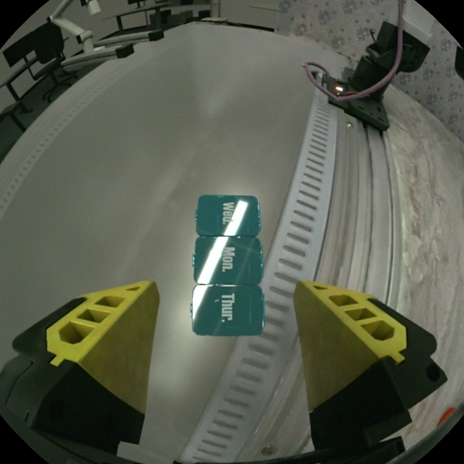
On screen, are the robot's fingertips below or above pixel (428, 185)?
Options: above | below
below
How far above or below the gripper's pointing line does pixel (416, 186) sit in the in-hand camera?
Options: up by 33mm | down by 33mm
up by 33mm
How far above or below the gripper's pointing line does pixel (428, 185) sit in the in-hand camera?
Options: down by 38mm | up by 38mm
up by 38mm
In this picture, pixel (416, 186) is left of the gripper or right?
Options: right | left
right
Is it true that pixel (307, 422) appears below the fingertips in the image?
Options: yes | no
yes
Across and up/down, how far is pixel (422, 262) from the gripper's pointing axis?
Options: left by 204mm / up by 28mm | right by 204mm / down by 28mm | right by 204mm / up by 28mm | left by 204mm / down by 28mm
right by 204mm / down by 28mm
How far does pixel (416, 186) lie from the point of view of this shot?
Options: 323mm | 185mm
185mm
